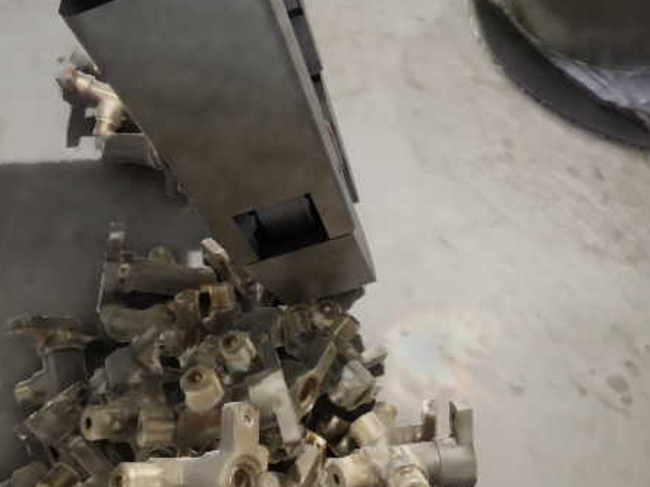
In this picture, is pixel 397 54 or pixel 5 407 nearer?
pixel 5 407

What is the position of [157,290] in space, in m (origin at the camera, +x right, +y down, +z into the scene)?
(-0.064, 0.019, 0.223)

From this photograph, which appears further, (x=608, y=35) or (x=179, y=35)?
(x=608, y=35)

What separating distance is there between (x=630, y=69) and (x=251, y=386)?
1.036ft

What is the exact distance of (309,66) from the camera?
0.724 ft

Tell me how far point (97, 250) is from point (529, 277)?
0.189 m

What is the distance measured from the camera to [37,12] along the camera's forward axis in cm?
34.0

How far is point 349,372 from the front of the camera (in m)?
0.194

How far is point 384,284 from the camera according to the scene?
25.1 cm

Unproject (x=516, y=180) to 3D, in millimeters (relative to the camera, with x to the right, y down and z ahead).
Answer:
(98, -31, 299)

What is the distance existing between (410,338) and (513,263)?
0.217 ft

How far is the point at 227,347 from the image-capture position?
0.553 ft

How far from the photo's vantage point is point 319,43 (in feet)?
1.153

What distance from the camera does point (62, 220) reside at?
0.255 meters

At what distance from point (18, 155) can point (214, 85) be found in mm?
195

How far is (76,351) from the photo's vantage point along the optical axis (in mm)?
198

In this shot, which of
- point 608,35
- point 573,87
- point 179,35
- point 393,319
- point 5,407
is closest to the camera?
point 179,35

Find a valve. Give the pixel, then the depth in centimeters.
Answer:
(363,471), 15.6 centimeters
